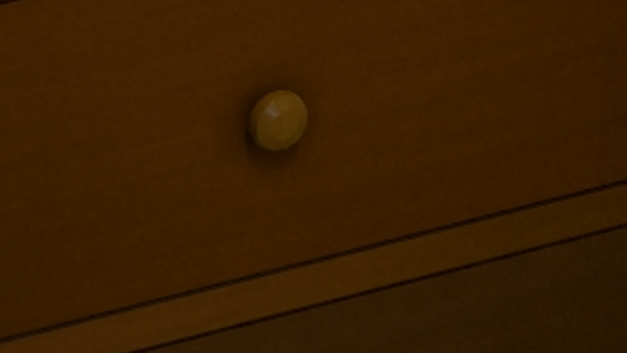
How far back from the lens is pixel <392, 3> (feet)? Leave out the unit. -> 10.2
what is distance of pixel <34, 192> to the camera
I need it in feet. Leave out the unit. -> 10.0
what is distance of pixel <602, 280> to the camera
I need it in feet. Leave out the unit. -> 10.8
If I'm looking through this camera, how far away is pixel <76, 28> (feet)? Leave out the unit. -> 9.9
